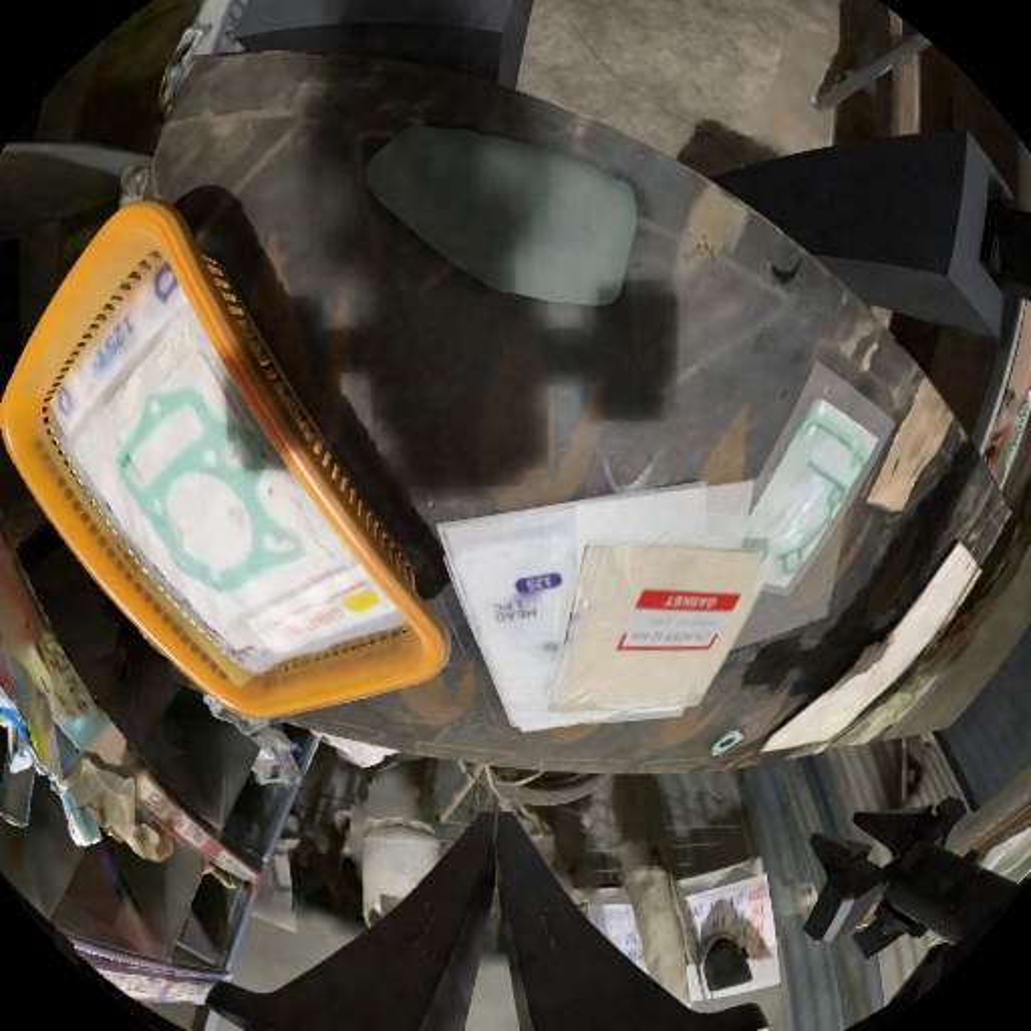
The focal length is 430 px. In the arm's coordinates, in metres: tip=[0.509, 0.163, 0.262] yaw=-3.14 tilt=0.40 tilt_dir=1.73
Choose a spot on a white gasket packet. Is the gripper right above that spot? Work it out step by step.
White gasket packet: pixel (520, 550)
Going straight down, the gripper lands at: (487, 493)
Offset right in the image ≈ 0.017 m
Offset up in the image ≈ -0.033 m
Image right, in the arm's axes = (cos(yaw), sin(yaw)) = (cos(-3.14), sin(-3.14)) = (-1.000, -0.002)
Image up, in the arm's axes = (-sin(yaw), cos(yaw)) = (0.002, -1.000)
Move = offset right × image right + offset up × image up = 0.017 × (-1.000, -0.002) + (-0.033) × (0.002, -1.000) = (-0.017, 0.033) m
New position = tip + move = (0.509, 0.163) + (-0.017, 0.033) = (0.492, 0.196) m
Length of the move = √((-0.017)² + 0.033²) = 0.037 m
Lined up (within 0.02 m)? 0.037 ≥ 0.02, so no
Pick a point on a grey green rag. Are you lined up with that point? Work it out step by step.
Grey green rag: pixel (544, 230)
Going straight down, the gripper lands at: (487, 493)
Offset right in the image ≈ 0.025 m
Offset up in the image ≈ 0.132 m
Image right, in the arm's axes = (cos(yaw), sin(yaw)) = (cos(-3.14), sin(-3.14)) = (-1.000, -0.002)
Image up, in the arm's axes = (-sin(yaw), cos(yaw)) = (0.002, -1.000)
Move = offset right × image right + offset up × image up = 0.025 × (-1.000, -0.002) + 0.132 × (0.002, -1.000) = (-0.025, -0.132) m
New position = tip + move = (0.509, 0.163) + (-0.025, -0.132) = (0.484, 0.031) m
Length of the move = √((-0.025)² + (-0.132)²) = 0.134 m
Lined up (within 0.02 m)? 0.134 ≥ 0.02, so no
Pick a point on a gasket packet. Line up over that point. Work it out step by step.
Gasket packet: pixel (667, 599)
Going straight down, the gripper lands at: (487, 493)
Offset right in the image ≈ 0.111 m
Offset up in the image ≈ -0.071 m
Image right, in the arm's axes = (cos(yaw), sin(yaw)) = (cos(-3.14), sin(-3.14)) = (-1.000, -0.002)
Image up, in the arm's axes = (-sin(yaw), cos(yaw)) = (0.002, -1.000)
Move = offset right × image right + offset up × image up = 0.111 × (-1.000, -0.002) + (-0.071) × (0.002, -1.000) = (-0.111, 0.071) m
New position = tip + move = (0.509, 0.163) + (-0.111, 0.071) = (0.398, 0.234) m
Length of the move = √((-0.111)² + 0.071²) = 0.132 m
Lined up before the move (within 0.02 m)? 0.132 ≥ 0.02, so no
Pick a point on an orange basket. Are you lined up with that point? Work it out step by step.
Orange basket: pixel (71, 321)
Going straight down, the gripper lands at: (487, 493)
Offset right in the image ≈ -0.195 m
Offset up in the image ≈ 0.131 m
Image right, in the arm's axes = (cos(yaw), sin(yaw)) = (cos(-3.14), sin(-3.14)) = (-1.000, -0.002)
Image up, in the arm's axes = (-sin(yaw), cos(yaw)) = (0.002, -1.000)
Move = offset right × image right + offset up × image up = -0.195 × (-1.000, -0.002) + 0.131 × (0.002, -1.000) = (0.195, -0.131) m
New position = tip + move = (0.509, 0.163) + (0.195, -0.131) = (0.704, 0.032) m
Length of the move = √(0.195² + (-0.131)²) = 0.235 m
Lined up (within 0.02 m)? 0.235 ≥ 0.02, so no
